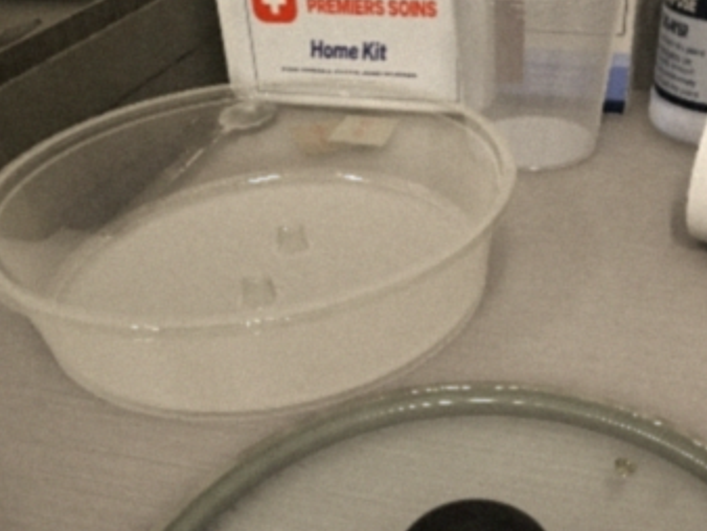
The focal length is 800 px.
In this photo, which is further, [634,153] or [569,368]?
[634,153]

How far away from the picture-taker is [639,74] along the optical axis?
0.61 metres

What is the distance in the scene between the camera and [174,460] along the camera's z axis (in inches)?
12.99

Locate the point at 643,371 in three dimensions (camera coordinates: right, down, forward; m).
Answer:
(0.130, 0.047, 0.342)

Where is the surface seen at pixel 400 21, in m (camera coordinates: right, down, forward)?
(0.036, -0.169, 0.581)

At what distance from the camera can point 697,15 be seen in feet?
1.61

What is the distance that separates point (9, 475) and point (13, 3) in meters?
0.54

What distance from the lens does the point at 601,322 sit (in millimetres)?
375

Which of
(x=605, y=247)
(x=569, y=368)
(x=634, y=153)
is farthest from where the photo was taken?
(x=634, y=153)

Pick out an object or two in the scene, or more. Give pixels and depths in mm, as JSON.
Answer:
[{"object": "clear cup", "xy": [549, 90], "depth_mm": 485}, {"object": "clear container", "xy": [197, 226], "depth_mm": 492}]

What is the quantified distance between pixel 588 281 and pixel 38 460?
27.0 cm

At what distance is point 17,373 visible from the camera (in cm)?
39.3

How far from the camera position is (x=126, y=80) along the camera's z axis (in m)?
0.57

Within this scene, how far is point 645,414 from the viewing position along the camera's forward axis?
0.30 meters

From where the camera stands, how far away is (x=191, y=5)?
0.64 meters

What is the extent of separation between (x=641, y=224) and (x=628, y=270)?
51 mm

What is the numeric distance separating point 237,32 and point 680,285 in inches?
15.25
